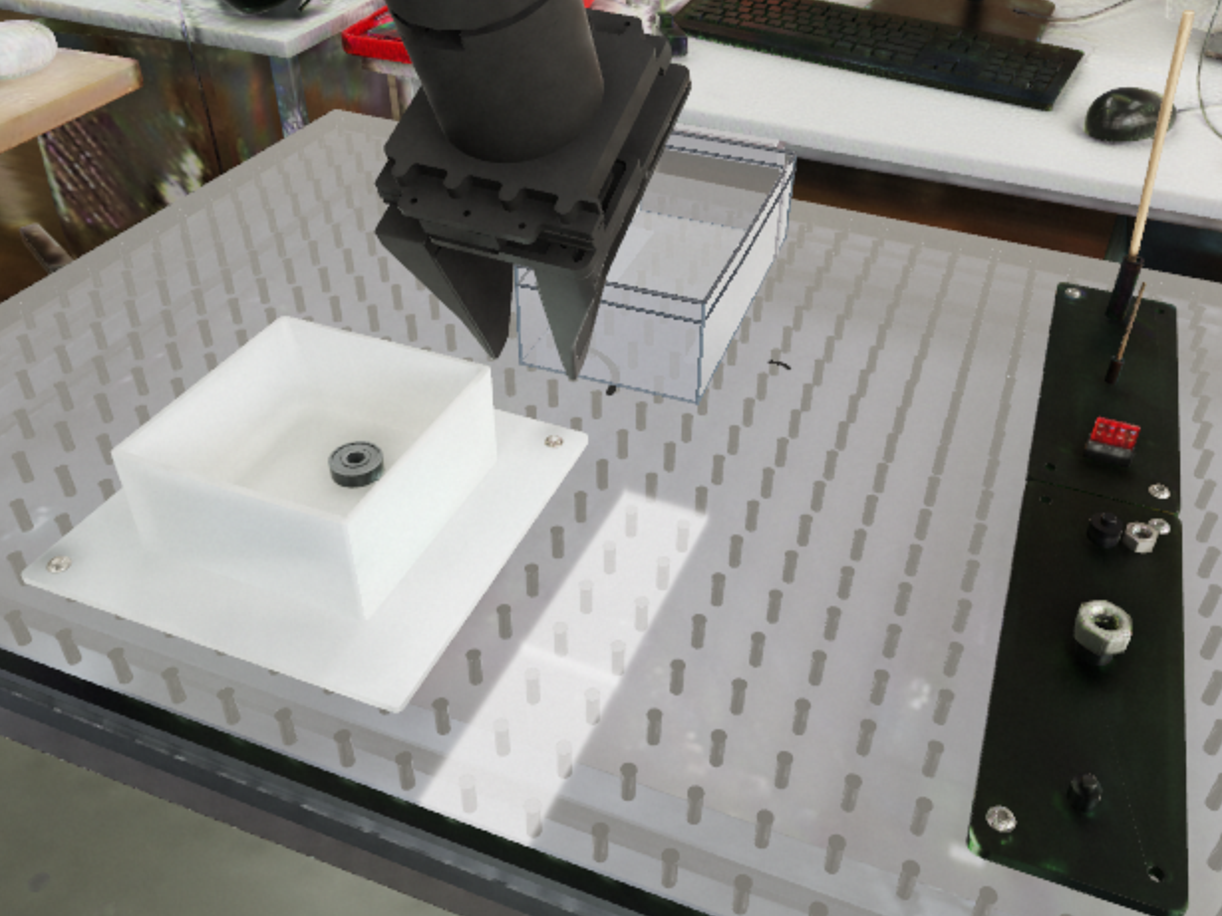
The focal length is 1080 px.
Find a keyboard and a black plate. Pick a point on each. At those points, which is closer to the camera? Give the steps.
Keyboard: at (1008, 68), depth ≈ 111.5 cm
Black plate: at (1091, 793), depth ≈ 36.6 cm
Comparison: 36.6 < 111.5
Closer to the camera: black plate
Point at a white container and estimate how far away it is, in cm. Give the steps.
Pixel: (469, 479)
Edge pixels: (162, 409), (466, 619)
Apparent size = √((466 − 162)² + (619 − 409)²) = 369 px
Actual size ≈ 15.3 cm
Depth = focal length × actual size ÷ apparent size = 1080 × 15.3 ÷ 369 = 44.8 cm
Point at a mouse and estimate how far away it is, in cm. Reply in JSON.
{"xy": [1113, 124], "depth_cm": 99.9}
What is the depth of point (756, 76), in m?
1.107
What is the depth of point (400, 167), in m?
0.357
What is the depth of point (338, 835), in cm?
40.9
